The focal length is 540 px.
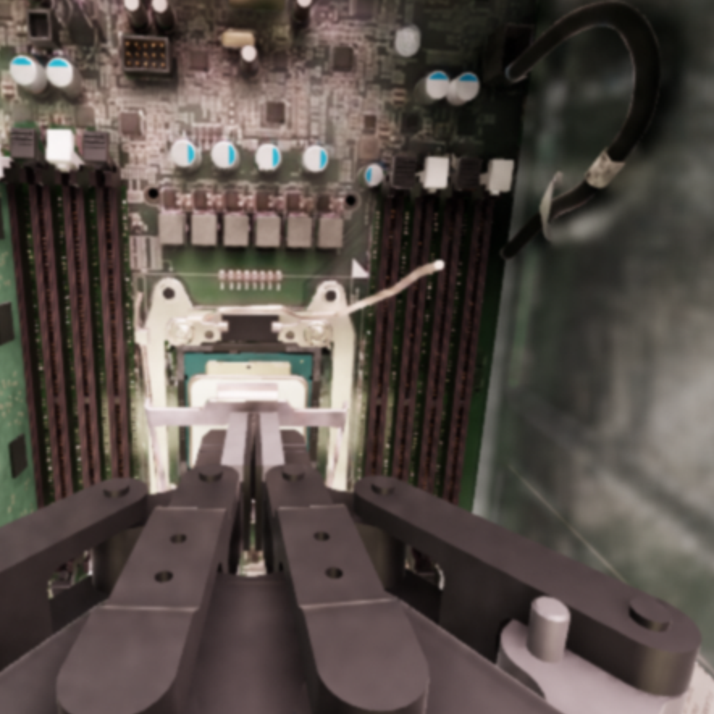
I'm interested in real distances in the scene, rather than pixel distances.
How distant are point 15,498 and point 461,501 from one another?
16.5 cm

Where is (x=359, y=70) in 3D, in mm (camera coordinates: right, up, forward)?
(0, 92, 174)

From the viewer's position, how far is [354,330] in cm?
19.6

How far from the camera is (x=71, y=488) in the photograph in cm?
18.5

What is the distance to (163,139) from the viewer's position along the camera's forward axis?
0.17 metres

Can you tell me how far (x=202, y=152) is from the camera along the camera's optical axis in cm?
17.1

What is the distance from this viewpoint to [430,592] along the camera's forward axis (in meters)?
0.11

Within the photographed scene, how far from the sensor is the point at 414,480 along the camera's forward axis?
0.21 meters

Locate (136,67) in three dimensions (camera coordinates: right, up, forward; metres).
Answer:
(-0.069, 0.090, 0.160)

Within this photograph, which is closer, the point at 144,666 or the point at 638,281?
the point at 144,666

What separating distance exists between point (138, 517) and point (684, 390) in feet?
0.39

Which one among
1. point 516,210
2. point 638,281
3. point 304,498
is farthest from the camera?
point 516,210

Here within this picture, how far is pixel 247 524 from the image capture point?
0.12m

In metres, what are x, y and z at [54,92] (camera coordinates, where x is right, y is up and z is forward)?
(-0.095, 0.083, 0.159)

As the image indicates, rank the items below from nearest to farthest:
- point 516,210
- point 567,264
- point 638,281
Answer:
point 638,281 < point 567,264 < point 516,210

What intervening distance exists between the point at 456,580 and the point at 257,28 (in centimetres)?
16.5

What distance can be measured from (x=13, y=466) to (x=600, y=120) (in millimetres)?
204

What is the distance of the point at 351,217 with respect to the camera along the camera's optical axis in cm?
18.5

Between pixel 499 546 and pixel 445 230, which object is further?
pixel 445 230

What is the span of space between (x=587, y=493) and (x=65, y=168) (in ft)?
0.58

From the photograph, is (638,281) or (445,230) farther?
(445,230)

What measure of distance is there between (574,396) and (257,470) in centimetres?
9.9

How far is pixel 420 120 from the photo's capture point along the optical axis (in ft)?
0.60
